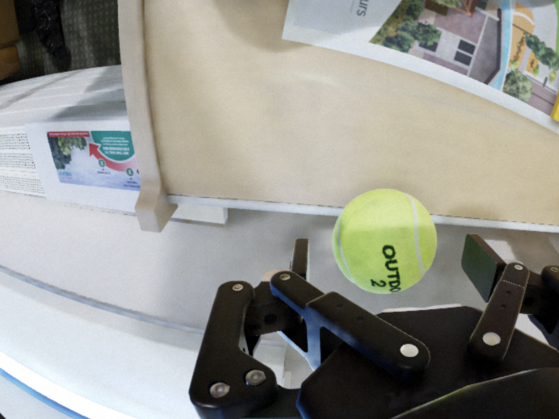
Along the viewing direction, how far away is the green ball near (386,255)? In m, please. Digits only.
0.153
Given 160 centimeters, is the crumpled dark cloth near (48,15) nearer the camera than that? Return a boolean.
true
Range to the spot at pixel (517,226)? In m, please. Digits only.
0.199
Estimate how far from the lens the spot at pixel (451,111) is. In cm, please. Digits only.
16.2
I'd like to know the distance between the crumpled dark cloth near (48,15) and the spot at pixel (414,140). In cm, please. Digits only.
127.4
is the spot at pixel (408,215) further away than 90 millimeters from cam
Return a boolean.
true
